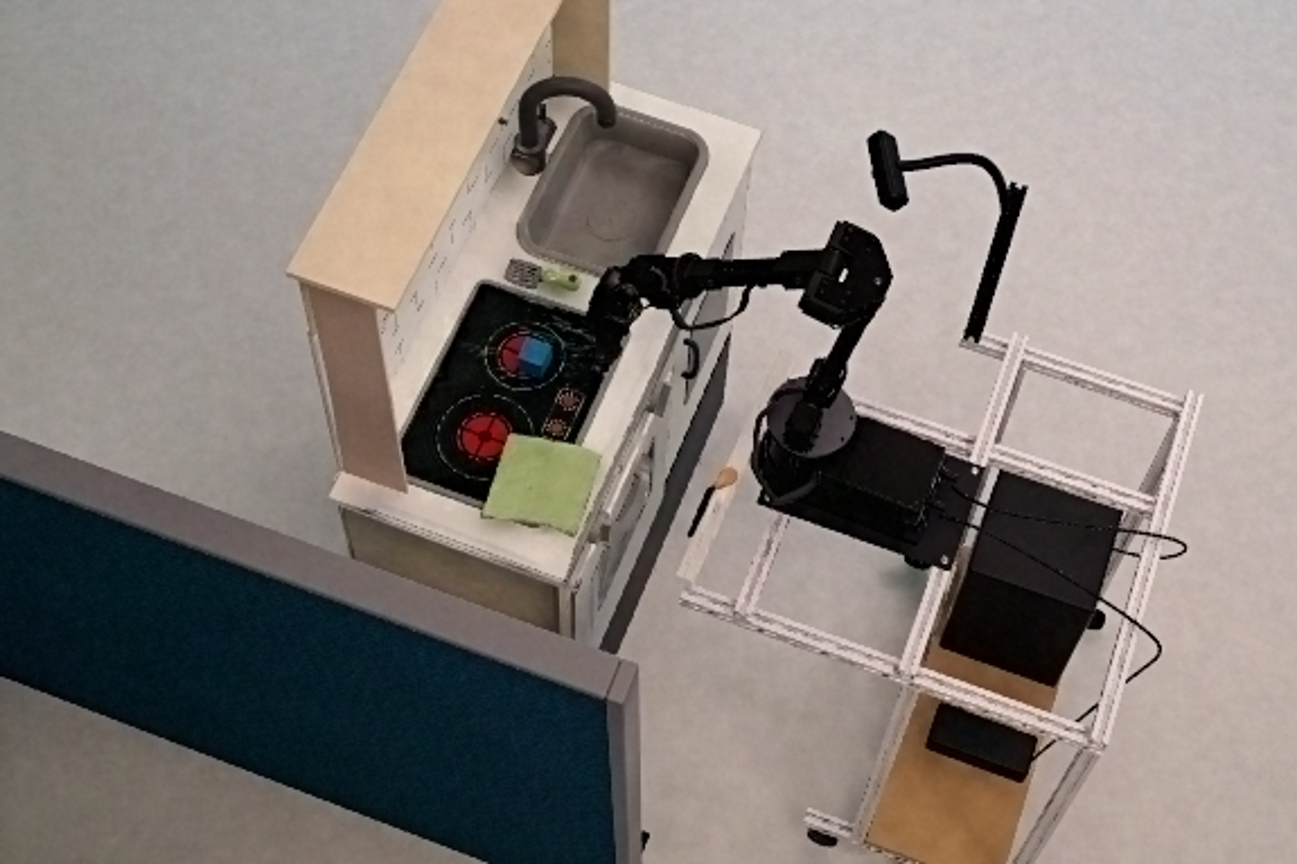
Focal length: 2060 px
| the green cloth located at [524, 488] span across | 0.11 meters |
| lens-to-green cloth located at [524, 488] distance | 2.28 meters |
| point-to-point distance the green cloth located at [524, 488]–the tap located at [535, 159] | 0.43 meters |
